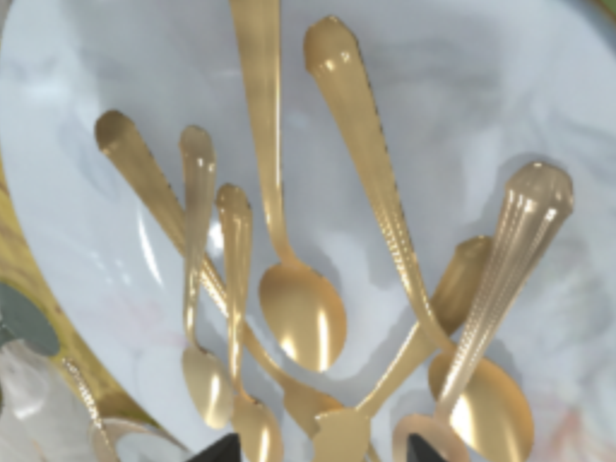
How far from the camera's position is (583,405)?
0.461 feet

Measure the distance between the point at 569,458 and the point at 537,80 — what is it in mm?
124

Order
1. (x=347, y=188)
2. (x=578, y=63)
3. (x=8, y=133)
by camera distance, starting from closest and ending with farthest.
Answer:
1. (x=578, y=63)
2. (x=347, y=188)
3. (x=8, y=133)

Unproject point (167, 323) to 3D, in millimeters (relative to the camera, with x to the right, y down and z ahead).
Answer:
(-66, 45, 240)

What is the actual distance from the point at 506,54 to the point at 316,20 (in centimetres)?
4.9

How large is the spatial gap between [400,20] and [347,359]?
128mm

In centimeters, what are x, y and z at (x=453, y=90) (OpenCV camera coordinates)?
(3.5, -3.3, 11.9)

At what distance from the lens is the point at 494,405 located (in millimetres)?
163

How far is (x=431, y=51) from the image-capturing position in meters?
0.12

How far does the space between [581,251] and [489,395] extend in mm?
68

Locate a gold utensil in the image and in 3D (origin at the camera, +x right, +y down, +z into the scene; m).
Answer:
(123, 150), at (-0.064, -0.027, 0.184)

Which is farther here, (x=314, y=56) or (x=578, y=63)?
(x=314, y=56)

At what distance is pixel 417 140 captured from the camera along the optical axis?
13.5 cm

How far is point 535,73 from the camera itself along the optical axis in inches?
4.03

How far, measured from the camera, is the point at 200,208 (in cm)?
17.5

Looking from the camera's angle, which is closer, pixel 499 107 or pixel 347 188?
pixel 499 107

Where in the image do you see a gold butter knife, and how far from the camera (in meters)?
(352, 431), 0.194 meters

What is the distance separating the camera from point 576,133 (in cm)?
10.4

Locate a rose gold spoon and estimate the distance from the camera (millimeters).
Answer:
(525,200), 115 millimeters

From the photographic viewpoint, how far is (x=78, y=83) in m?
0.18
